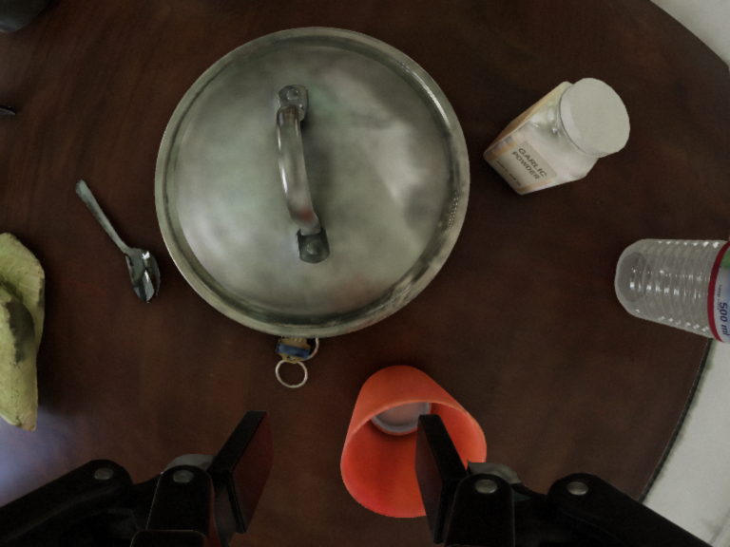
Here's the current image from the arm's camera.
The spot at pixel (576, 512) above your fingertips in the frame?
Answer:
no
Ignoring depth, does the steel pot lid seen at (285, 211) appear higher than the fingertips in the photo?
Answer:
yes
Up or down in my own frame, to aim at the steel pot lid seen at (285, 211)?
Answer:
up
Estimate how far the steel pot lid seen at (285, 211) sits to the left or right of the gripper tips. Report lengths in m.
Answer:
left: 0.037
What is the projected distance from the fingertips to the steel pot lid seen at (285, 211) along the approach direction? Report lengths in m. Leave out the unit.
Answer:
0.095
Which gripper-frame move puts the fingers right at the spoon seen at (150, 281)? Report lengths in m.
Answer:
left: 0.146, up: 0.037 and forward: 0.124
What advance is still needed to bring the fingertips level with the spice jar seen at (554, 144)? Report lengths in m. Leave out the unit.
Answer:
0.058
